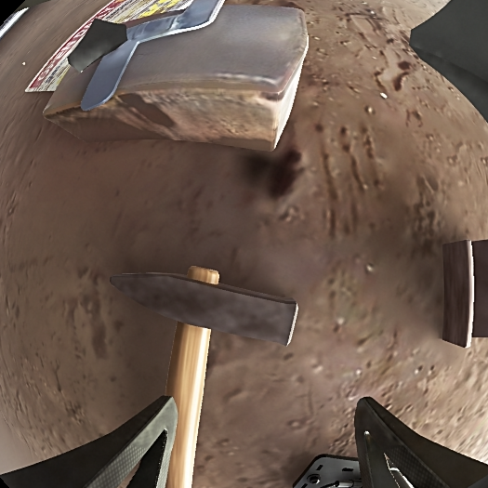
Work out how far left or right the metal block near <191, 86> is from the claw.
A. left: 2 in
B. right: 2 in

A.

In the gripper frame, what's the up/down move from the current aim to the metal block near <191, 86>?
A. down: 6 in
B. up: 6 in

B.

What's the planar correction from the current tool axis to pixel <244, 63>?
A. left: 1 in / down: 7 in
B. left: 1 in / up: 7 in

B.

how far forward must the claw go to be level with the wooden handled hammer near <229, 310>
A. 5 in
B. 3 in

B.

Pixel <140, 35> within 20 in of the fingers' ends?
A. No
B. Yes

B.

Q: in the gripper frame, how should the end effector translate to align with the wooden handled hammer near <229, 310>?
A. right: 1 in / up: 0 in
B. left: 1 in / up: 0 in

B.

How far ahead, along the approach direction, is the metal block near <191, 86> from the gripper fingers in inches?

3 in

